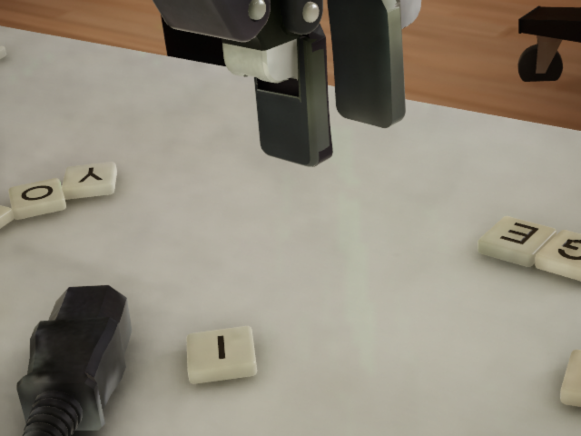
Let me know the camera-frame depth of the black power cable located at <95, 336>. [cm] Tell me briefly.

About 30.6 centimetres from the camera.

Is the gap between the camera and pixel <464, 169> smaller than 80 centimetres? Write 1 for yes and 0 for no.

1

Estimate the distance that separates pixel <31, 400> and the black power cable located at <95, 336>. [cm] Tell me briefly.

I'd say 2.4 centimetres.

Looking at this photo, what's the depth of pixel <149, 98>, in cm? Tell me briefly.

Its depth is about 49.2 centimetres.

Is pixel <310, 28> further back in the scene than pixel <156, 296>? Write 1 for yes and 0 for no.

0

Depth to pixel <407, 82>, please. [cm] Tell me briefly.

201.7 centimetres or so.

